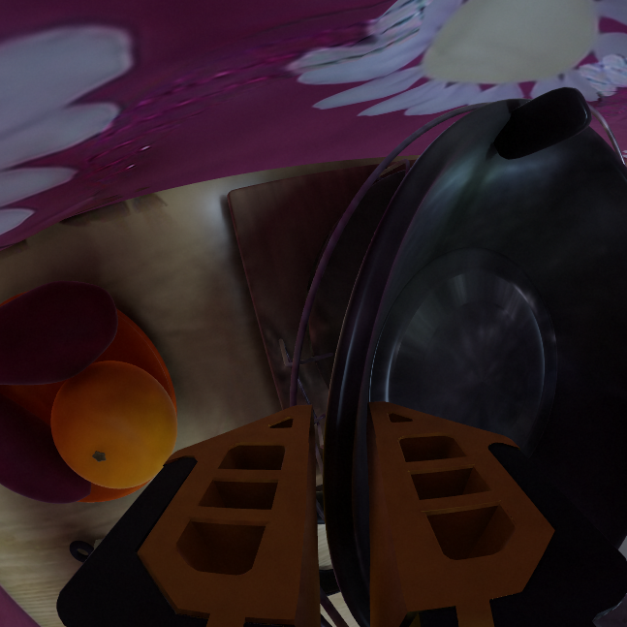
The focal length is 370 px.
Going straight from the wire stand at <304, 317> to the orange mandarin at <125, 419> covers 4.6 inches.
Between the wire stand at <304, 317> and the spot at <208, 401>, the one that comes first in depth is the wire stand at <304, 317>.
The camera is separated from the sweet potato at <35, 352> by 5.7 inches.
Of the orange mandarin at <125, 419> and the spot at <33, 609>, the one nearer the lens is the orange mandarin at <125, 419>.
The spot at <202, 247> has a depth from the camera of 8.6 inches.
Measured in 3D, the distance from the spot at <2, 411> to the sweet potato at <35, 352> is 2.5 inches.
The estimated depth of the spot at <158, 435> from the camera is 6.9 inches.
